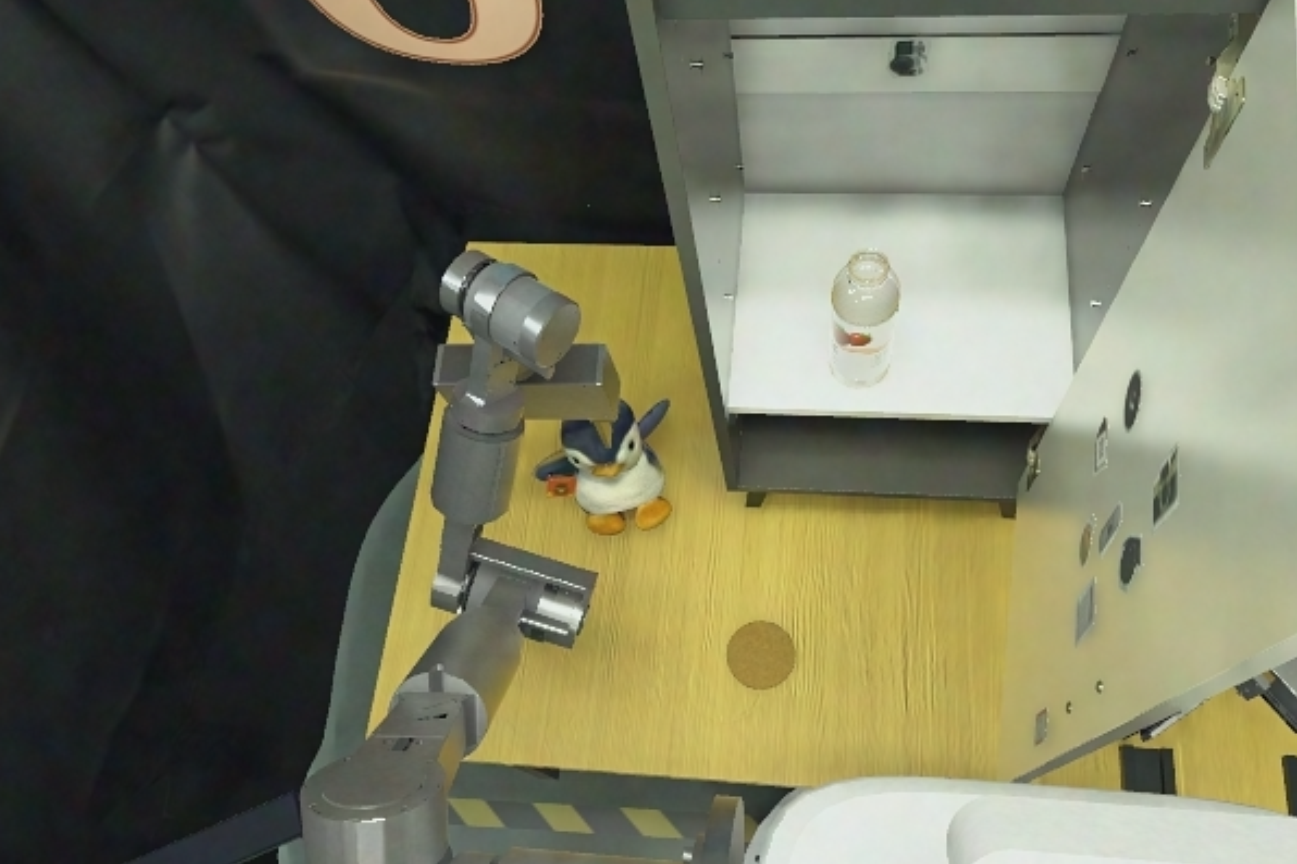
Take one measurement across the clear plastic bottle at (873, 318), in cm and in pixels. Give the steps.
True size ≈ 6.2 cm
Endpoints: (831, 317), (896, 320)
Size in the image = √((896 - 831)² + (320 - 317)²) = 65 px
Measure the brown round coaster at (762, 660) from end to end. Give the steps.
True size ≈ 9.0 cm
Endpoints: (760, 620), (760, 689)
Size in the image = 689 - 620 = 69 px
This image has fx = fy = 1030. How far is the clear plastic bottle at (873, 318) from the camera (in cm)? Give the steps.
Distance from the camera = focal length × true size / size in the image = 1030 × 6.2 / 65 = 98.2 cm
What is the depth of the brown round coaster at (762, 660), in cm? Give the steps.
Distance from the camera = focal length × true size / size in the image = 1030 × 9.0 / 69 = 134.3 cm
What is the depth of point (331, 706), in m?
2.14
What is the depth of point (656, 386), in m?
1.51
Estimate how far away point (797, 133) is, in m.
1.12
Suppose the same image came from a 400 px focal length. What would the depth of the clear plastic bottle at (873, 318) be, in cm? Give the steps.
Distance from the camera = focal length × true size / size in the image = 400 × 6.2 / 65 = 38.2 cm
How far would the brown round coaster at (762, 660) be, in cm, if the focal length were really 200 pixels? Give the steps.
Distance from the camera = focal length × true size / size in the image = 200 × 9.0 / 69 = 26.1 cm
